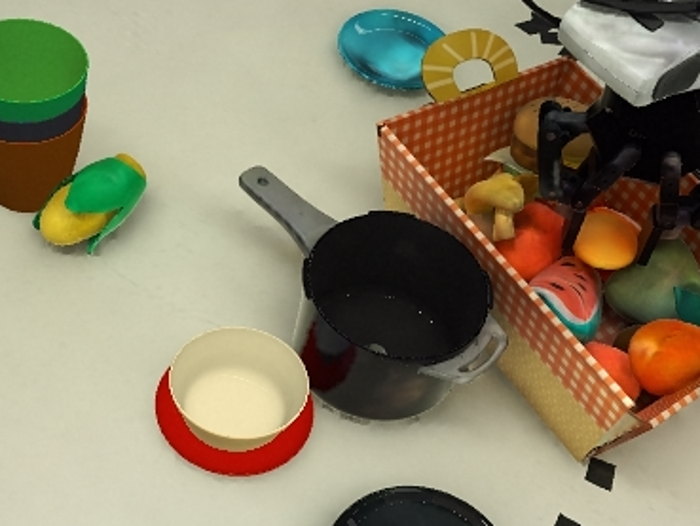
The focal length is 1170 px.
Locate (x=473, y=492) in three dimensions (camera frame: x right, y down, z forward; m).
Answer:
(0.076, 0.141, 0.717)

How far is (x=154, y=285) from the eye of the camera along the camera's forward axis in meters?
0.777

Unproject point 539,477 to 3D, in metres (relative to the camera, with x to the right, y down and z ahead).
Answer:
(0.119, 0.135, 0.733)

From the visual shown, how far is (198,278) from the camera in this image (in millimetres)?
788

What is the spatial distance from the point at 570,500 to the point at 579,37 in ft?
0.967

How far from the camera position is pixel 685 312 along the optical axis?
2.503 ft

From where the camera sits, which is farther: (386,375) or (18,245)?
(18,245)

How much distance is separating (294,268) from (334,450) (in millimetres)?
144

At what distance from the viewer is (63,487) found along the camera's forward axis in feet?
2.214

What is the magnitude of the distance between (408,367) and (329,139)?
27.0cm

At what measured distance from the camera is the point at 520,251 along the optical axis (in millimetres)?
795

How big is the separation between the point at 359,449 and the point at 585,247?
7.86 inches

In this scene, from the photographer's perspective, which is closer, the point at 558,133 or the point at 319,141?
the point at 558,133

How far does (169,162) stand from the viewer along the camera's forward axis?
0.851 meters

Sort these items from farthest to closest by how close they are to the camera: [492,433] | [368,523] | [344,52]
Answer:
1. [344,52]
2. [492,433]
3. [368,523]

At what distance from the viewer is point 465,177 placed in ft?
2.799

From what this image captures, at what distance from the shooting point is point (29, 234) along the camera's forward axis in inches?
30.98
